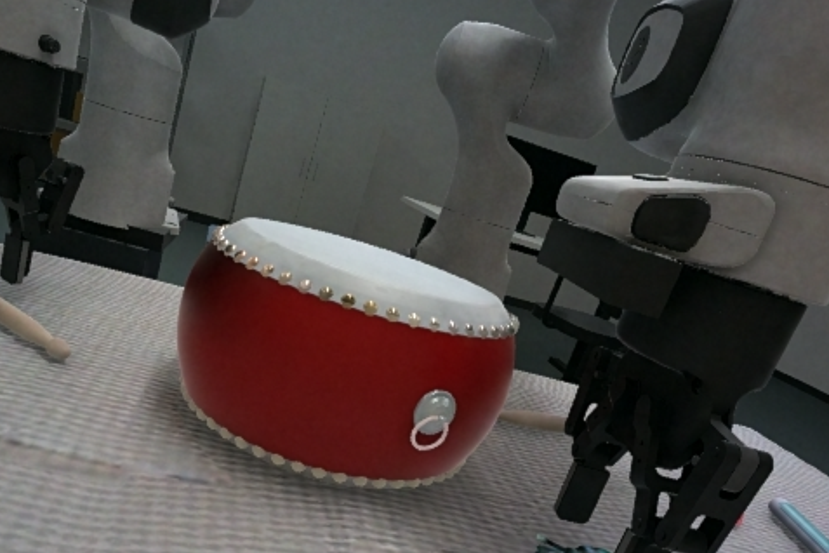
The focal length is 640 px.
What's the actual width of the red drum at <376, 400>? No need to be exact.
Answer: 22 cm
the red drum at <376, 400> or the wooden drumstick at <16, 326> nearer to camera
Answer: the red drum
